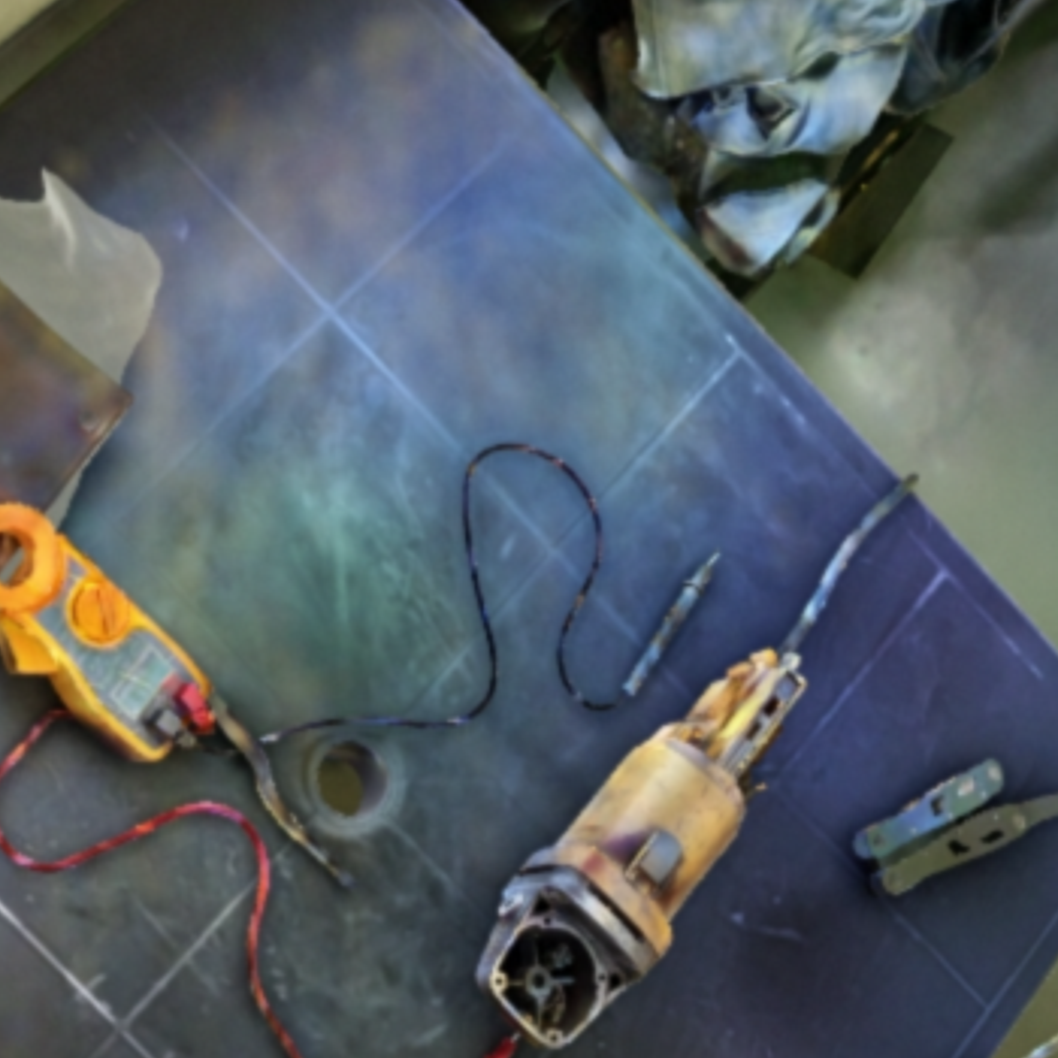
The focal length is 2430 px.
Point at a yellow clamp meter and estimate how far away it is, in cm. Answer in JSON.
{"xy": [43, 609], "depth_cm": 118.5}
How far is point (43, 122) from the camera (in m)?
1.297
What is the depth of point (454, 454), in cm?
133.9
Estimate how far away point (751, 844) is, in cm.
134.9
